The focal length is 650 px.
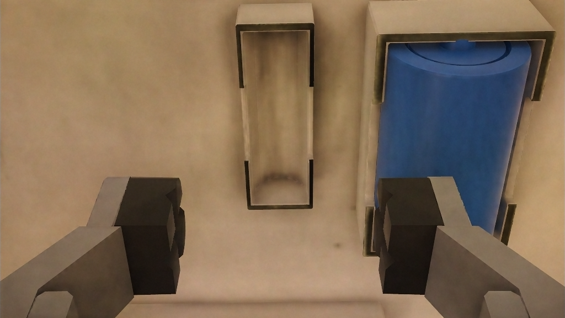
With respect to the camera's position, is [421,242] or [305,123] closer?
[421,242]

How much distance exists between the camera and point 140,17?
0.529ft

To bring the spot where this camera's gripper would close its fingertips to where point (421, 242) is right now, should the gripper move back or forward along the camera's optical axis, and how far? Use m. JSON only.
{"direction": "back", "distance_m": 0.018}

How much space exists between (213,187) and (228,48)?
4.5cm

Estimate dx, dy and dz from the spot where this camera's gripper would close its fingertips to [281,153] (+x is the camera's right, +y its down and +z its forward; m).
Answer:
(0.000, -0.010, 0.047)

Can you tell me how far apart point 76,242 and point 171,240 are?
17mm

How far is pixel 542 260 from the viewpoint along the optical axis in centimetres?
20.7

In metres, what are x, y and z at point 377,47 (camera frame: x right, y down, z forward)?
(0.021, -0.025, 0.144)

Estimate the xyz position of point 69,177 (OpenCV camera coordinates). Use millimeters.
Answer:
(-62, 5, 189)

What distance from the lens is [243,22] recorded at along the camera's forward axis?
15.0cm

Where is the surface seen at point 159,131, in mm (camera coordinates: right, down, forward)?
(-34, -8, 180)

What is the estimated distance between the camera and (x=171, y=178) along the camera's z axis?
129mm

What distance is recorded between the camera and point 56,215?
0.646ft

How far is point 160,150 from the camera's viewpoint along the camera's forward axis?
0.184 m

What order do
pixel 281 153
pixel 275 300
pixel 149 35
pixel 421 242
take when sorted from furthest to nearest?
1. pixel 275 300
2. pixel 281 153
3. pixel 149 35
4. pixel 421 242

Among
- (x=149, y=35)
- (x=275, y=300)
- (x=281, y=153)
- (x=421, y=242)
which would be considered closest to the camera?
(x=421, y=242)

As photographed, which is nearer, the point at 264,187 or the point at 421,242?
the point at 421,242

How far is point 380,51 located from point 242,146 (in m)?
0.055

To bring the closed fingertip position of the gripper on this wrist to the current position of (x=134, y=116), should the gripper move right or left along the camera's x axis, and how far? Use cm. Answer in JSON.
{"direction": "left", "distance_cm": 4.0}

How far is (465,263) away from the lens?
11.2 cm

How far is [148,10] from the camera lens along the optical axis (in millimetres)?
160

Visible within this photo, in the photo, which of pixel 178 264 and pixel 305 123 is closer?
pixel 178 264

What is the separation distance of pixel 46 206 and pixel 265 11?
9.2 centimetres

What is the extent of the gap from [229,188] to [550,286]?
0.107 metres

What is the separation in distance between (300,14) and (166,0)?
0.033 m

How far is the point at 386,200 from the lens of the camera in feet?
0.413

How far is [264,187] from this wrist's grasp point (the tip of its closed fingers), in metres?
0.048
